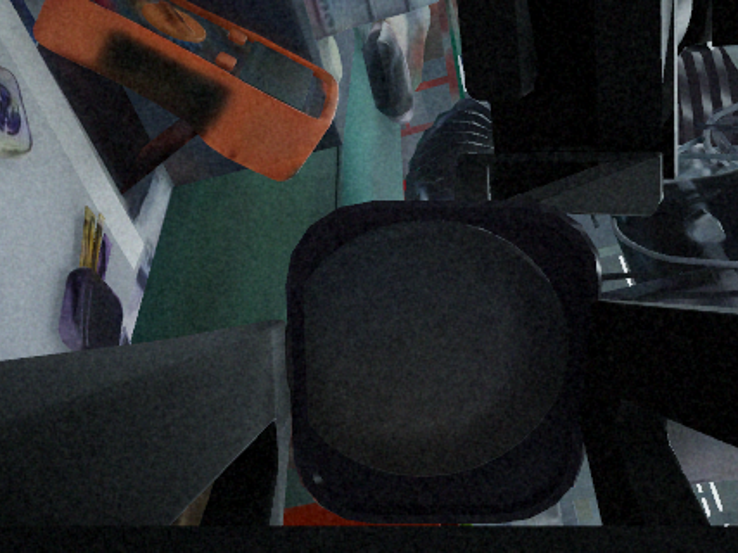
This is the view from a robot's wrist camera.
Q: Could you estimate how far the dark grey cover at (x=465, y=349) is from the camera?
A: 0.101m
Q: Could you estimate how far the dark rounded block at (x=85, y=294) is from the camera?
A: 0.453m
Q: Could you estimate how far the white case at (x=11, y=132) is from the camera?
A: 0.422m
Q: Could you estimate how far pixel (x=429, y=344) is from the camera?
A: 0.100m
